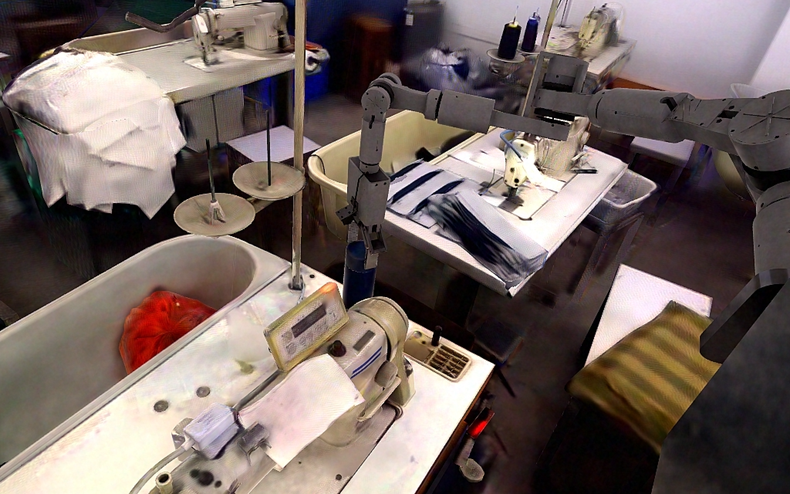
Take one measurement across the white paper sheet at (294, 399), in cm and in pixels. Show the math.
Physical size ≈ 9.3 cm
Edge pixels: (280, 381), (321, 433)
Size in pixels = sqrt((321 - 280)^2 + (433 - 381)^2) = 66 px
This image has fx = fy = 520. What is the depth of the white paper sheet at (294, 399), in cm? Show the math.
Distance = focal length * physical size / size in pixels = 520 * 9.3 / 66 = 73.3 cm
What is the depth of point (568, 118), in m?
0.823
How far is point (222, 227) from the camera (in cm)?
84.6
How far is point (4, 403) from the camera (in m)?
1.083
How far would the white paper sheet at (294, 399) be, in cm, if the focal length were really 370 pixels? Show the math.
Distance = focal length * physical size / size in pixels = 370 * 9.3 / 66 = 52.1 cm
